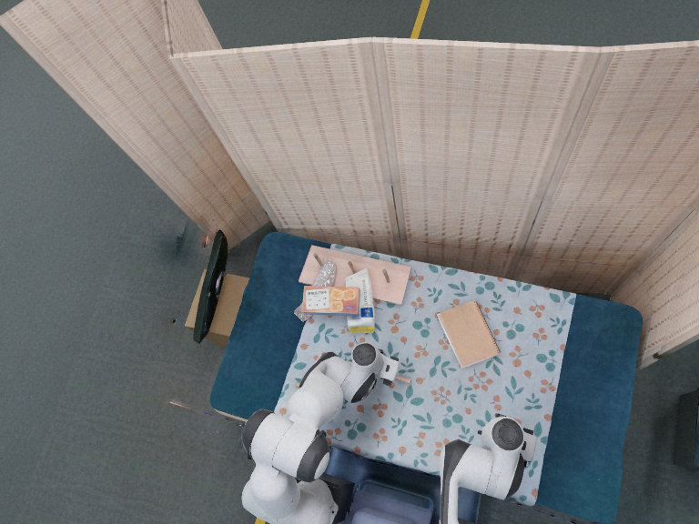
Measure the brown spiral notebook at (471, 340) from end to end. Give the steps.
True span ≈ 21.0 cm
Opposite edges: (456, 306), (481, 361)
Span in pixels = √((481 - 456)² + (361 - 306)²) = 60 px
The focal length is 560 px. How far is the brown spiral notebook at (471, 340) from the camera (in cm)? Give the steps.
Distance = focal length · true span / span in pixels = 560 · 21.0 / 60 = 196.0 cm
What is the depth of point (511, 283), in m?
2.032
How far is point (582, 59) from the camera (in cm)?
120.9
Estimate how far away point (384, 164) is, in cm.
178.5
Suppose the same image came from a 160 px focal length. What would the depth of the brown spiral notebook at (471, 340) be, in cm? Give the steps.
Distance = focal length · true span / span in pixels = 160 · 21.0 / 60 = 56.0 cm
